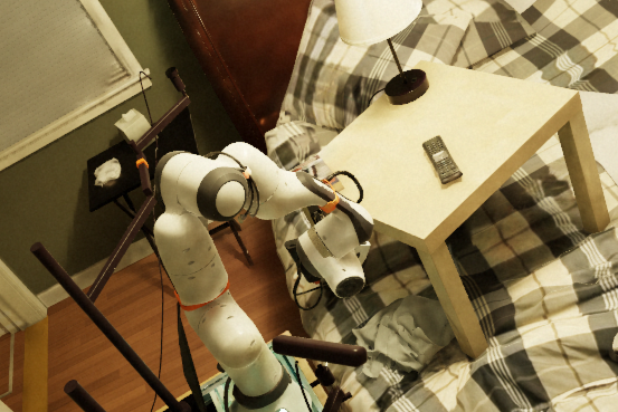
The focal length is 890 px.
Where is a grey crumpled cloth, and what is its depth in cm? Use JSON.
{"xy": [430, 329], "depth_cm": 233.8}
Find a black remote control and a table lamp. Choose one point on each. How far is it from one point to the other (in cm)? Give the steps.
Black remote control: pixel (444, 173), depth ≈ 211.3 cm
Table lamp: pixel (364, 2), depth ≈ 218.9 cm
Difference across the image ≈ 47.2 cm
Depth difference = 218.9 - 211.3 = 7.6 cm
Straight-line distance = √(difference across the image² + depth difference²) = √(47.2² + 7.6²) = 47.8 cm
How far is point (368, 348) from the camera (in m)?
2.450
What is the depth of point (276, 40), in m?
3.414
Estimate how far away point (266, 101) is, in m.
3.543
